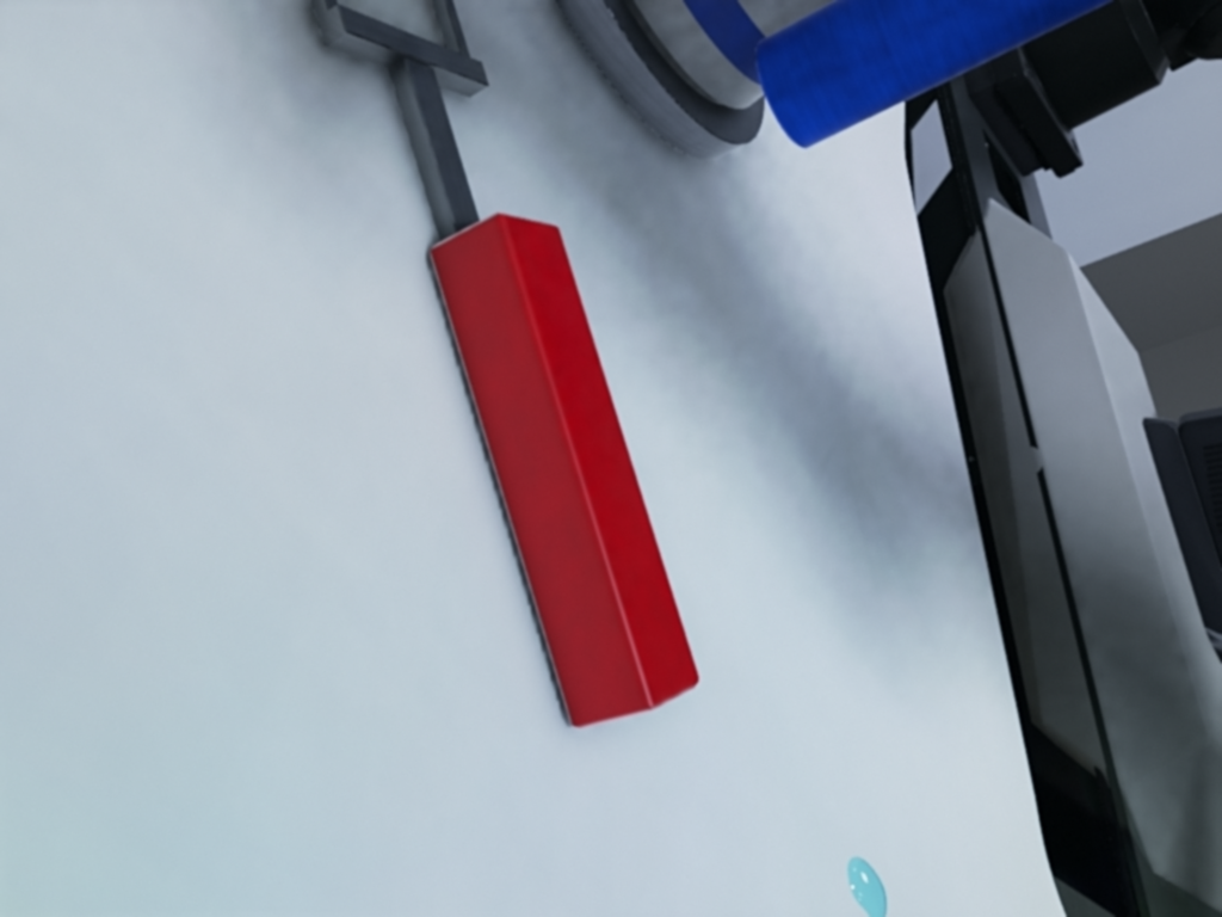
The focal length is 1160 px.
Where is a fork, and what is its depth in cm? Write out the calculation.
Position in the image: (544, 439)
Endpoints: (403, 30), (650, 711)
Apparent size = √((650 - 403)² + (711 - 30)²) = 724 px
Actual size ≈ 11.7 cm
Distance = focal length · actual size / apparent size = 1160 · 11.7 / 724 = 18.7 cm
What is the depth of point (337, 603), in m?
0.147
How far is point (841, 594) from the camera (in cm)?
29.4
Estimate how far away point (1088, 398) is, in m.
0.543
